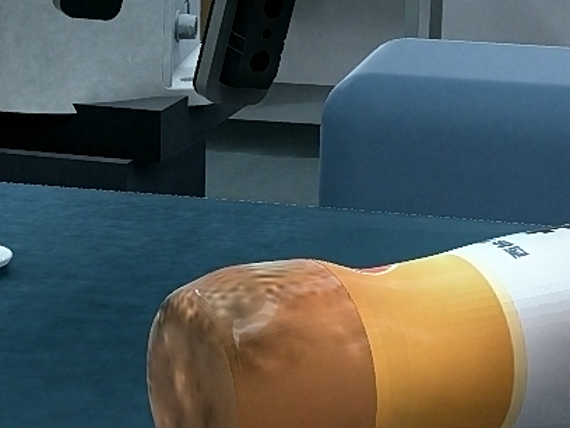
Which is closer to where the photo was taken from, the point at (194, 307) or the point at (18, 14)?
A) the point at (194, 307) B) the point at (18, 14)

A)

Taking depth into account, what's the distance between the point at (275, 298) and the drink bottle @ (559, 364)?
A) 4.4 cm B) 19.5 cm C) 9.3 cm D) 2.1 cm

C)

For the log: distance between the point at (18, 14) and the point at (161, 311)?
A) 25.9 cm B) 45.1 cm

B)

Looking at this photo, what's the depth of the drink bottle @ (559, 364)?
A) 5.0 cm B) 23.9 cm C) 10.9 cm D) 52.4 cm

D)

